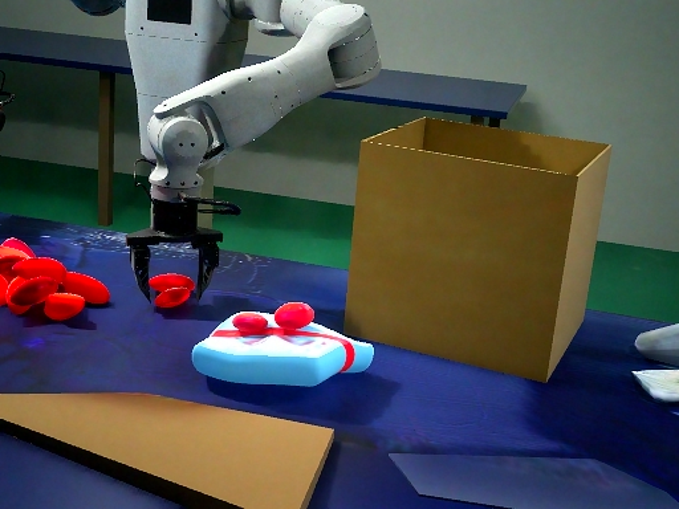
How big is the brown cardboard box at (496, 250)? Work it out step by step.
Real span ≈ 39.3 cm
Endpoints: (352, 226), (592, 266)
Apparent span = sqrt((592 - 352)^2 + (266 - 226)^2) = 243 px
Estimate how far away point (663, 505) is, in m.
1.126
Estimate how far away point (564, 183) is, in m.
1.355
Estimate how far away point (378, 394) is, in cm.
135.4
